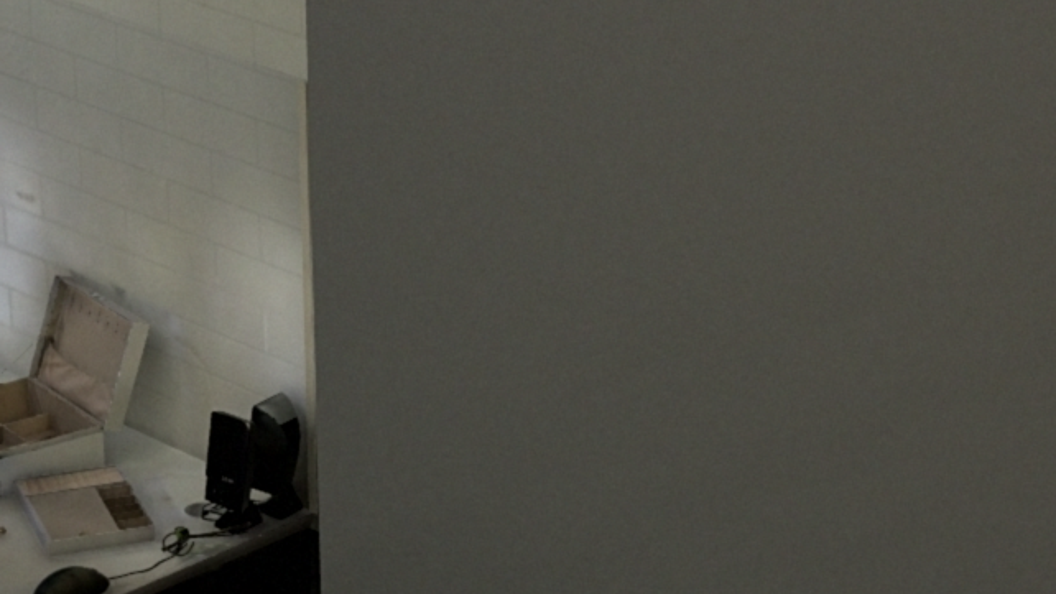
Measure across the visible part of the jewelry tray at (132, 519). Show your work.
Physical size: about 16.2 cm
Opposite edges: (28, 518), (139, 501)
Size in pixels = sqrt((139 - 28)^2 + (518 - 501)^2) = 112 px
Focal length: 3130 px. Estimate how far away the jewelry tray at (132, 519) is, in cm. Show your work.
Depth = focal length * physical size / size in pixels = 3130 * 16.2 / 112 = 452.7 cm
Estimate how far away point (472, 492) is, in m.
6.284
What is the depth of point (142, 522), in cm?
442.6
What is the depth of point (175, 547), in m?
4.395
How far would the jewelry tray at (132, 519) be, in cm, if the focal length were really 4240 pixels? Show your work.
Depth = focal length * physical size / size in pixels = 4240 * 16.2 / 112 = 613.3 cm
